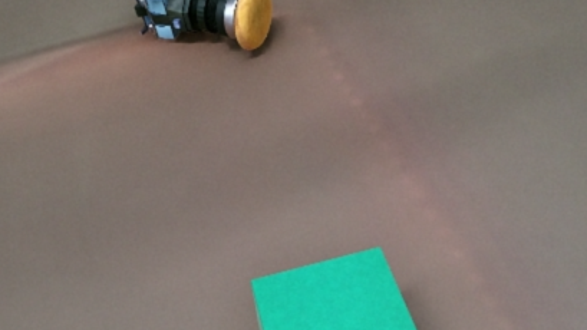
Question: Determine the distance from the spot at 149,55 to the spot at 287,213. I need it in centimetres.
Answer: roughly 14.4 centimetres

Question: How far off is the spot at 323,134 from whoever took this picture? I need it in centimetres.
Answer: roughly 34.9 centimetres

Question: What's the distance to the spot at 149,55 from the camera position? I need it in centimetres.
Answer: roughly 39.8 centimetres

Question: What depth would a depth sensor at the camera report for the spot at 287,213? I need it in centimetres.
Answer: roughly 31.7 centimetres

